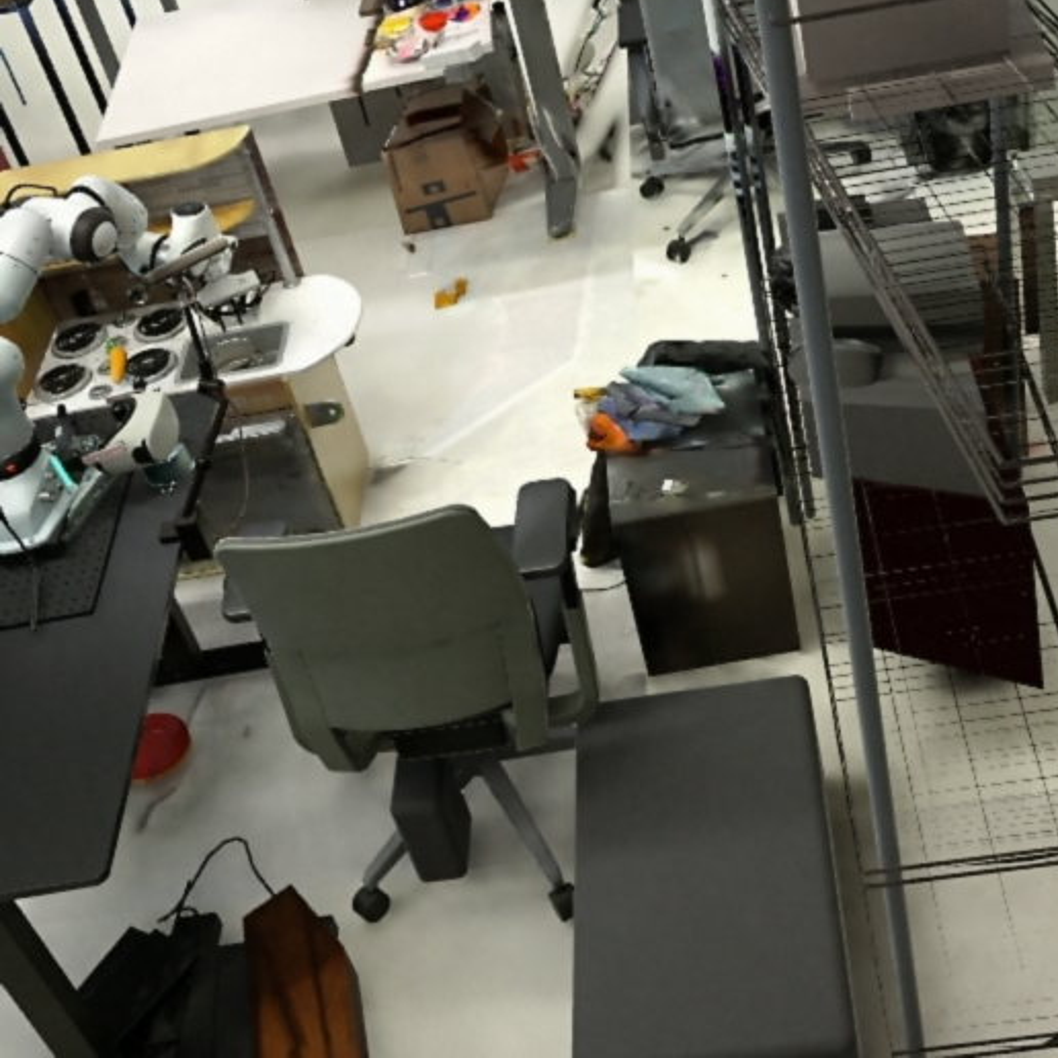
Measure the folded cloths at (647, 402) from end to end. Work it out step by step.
True size ~ 29.8 cm
Edge pixels: (580, 425), (711, 382)
Size in pixels = sqrt((711 - 580)**2 + (425 - 382)**2) = 138 px
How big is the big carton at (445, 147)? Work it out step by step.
True size ~ 46.1 cm
Edge pixels: (429, 90), (468, 223)
Size in pixels = sqrt((468 - 429)**2 + (223 - 90)**2) = 139 px
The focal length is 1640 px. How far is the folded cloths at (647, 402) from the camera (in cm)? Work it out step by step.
Distance = focal length * true size / size in pixels = 1640 * 29.8 / 138 = 354.1 cm
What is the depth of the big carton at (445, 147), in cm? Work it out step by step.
Distance = focal length * true size / size in pixels = 1640 * 46.1 / 139 = 543.9 cm
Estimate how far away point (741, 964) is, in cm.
258.5
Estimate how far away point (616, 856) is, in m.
2.788
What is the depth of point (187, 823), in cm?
342.6
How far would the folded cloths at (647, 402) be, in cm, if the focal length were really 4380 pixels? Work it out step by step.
Distance = focal length * true size / size in pixels = 4380 * 29.8 / 138 = 945.8 cm
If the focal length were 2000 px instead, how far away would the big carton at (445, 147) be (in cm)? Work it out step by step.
Distance = focal length * true size / size in pixels = 2000 * 46.1 / 139 = 663.3 cm
